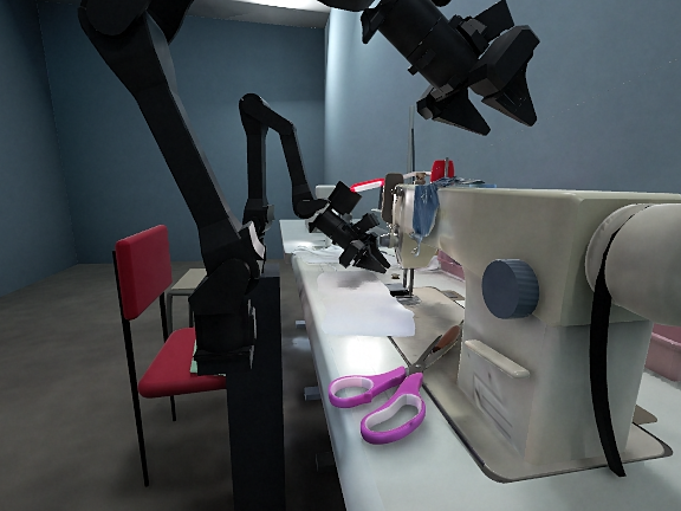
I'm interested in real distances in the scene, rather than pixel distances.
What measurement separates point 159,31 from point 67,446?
154.1cm

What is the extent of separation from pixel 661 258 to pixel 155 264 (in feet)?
4.005

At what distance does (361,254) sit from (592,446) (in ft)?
1.756

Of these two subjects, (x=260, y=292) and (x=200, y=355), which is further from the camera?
(x=260, y=292)

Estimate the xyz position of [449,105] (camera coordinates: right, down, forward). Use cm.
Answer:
(15.0, -20.6, 46.7)

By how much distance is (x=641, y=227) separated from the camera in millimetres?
205

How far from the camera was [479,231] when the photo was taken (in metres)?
0.342

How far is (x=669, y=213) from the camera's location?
198 millimetres

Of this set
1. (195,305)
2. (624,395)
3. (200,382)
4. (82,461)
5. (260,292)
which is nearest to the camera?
(624,395)

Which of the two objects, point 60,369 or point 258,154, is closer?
point 258,154

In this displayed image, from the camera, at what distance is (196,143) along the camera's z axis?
1.219 ft

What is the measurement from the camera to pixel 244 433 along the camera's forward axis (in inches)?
35.30

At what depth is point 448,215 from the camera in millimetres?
411

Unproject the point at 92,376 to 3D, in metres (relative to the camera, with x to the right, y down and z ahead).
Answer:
(-1.238, 0.606, 1.705)

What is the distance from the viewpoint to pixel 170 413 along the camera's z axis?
144.5 cm

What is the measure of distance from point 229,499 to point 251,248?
105.2 centimetres

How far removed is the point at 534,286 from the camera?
262 mm

